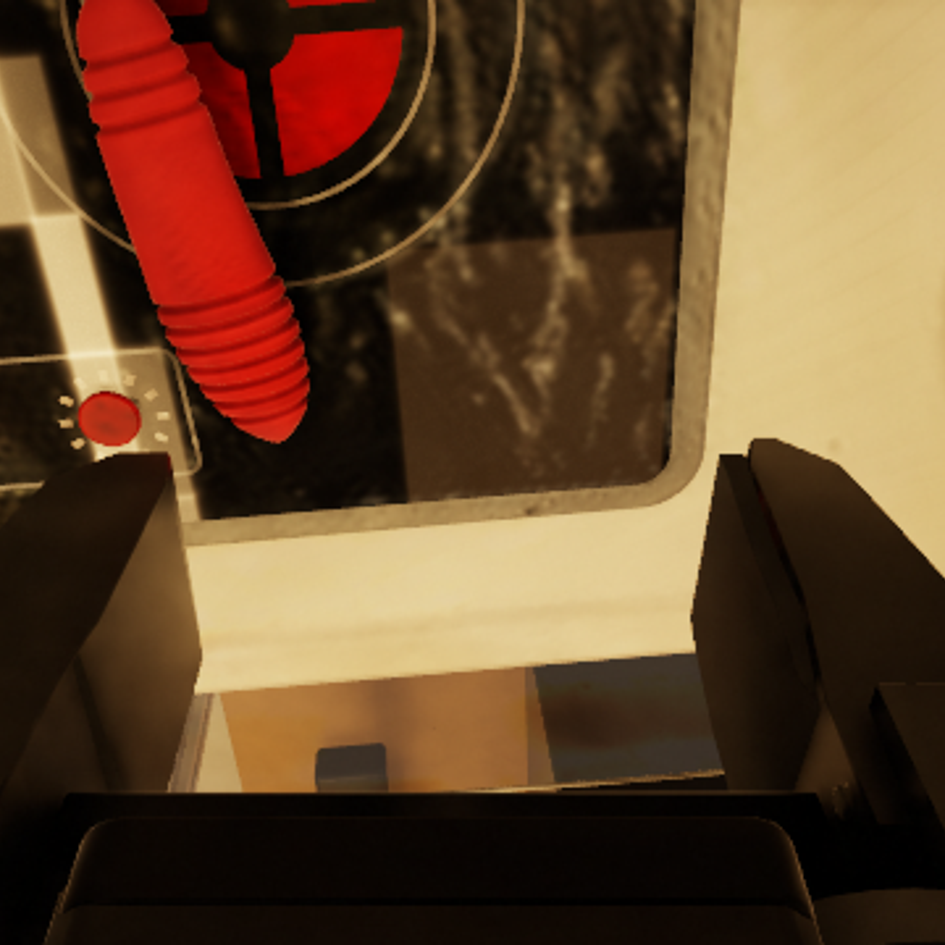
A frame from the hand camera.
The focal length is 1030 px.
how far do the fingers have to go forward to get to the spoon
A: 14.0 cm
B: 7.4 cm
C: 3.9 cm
B
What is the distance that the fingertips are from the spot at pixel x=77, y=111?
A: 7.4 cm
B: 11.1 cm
B
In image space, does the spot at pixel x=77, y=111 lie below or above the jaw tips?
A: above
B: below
A
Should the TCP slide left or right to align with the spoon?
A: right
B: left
B
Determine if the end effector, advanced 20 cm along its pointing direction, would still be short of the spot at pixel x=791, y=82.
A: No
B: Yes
A
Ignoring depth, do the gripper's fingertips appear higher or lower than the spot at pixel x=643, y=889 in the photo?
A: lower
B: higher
B
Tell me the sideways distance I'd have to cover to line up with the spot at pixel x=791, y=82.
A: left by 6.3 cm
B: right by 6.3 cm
B
